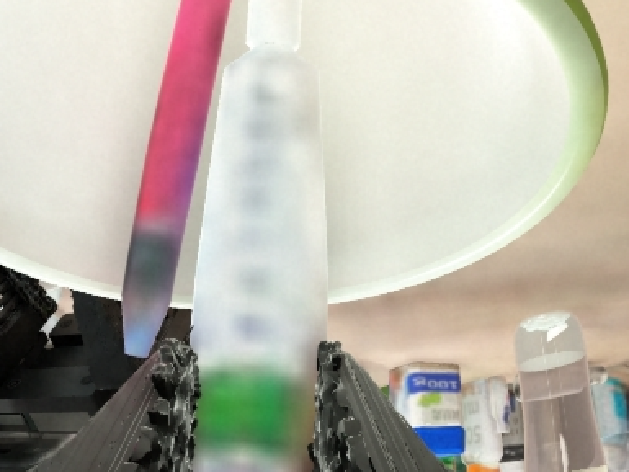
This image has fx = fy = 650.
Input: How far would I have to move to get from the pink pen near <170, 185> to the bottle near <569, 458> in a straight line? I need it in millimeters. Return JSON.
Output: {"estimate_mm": 409}
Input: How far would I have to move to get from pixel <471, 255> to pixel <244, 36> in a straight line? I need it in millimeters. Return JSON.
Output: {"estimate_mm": 75}
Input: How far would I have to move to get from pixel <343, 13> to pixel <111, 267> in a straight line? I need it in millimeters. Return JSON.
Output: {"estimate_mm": 74}
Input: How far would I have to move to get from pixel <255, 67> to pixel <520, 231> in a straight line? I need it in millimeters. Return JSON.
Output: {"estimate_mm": 49}
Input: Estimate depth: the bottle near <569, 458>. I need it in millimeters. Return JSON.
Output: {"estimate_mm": 421}
